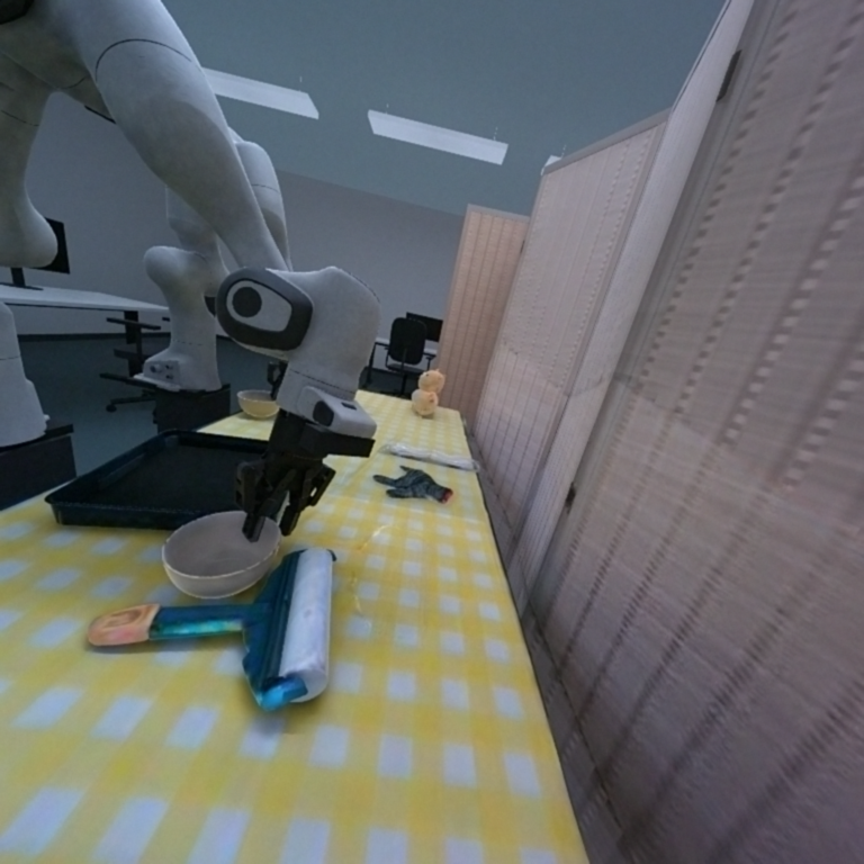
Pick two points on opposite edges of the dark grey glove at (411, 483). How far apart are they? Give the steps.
Actual span ~ 16.7 cm
Edge pixels: (373, 479), (447, 487)
Span in the image = sqrt((447 - 373)**2 + (487 - 479)**2) = 74 px
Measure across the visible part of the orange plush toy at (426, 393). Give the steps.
Actual span ~ 18.6 cm
Edge pixels: (419, 415), (434, 371)
Span in the image = sqrt((434 - 419)**2 + (415 - 371)**2) = 46 px
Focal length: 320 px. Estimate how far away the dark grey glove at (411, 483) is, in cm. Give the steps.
Distance from the camera = focal length * actual span / span in the image = 320 * 16.7 / 74 = 72.2 cm
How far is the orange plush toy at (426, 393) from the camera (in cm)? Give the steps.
Distance from the camera = focal length * actual span / span in the image = 320 * 18.6 / 46 = 129.4 cm
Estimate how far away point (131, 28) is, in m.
0.306
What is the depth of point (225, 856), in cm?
20.1
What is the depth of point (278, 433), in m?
0.375
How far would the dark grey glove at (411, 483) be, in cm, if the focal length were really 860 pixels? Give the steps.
Distance from the camera = focal length * actual span / span in the image = 860 * 16.7 / 74 = 194.1 cm
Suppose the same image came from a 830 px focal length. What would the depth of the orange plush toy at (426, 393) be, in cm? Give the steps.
Distance from the camera = focal length * actual span / span in the image = 830 * 18.6 / 46 = 335.6 cm
